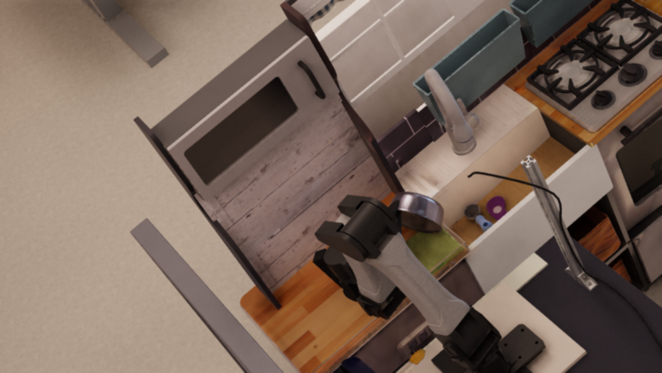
the purple utensil at [494, 210] range from camera: 2.88 m.
camera depth of the knob at [626, 73]: 2.81 m.
the silver metal container at [425, 214] camera depth: 2.69 m.
camera range to pixel [420, 327]: 2.76 m.
the microwave door at [235, 135] depth value: 2.55 m.
depth reading for the tap spout at [434, 79]: 2.69 m.
depth order pixel [589, 84] vs pixel [143, 107] - farther: Pixel [143, 107].
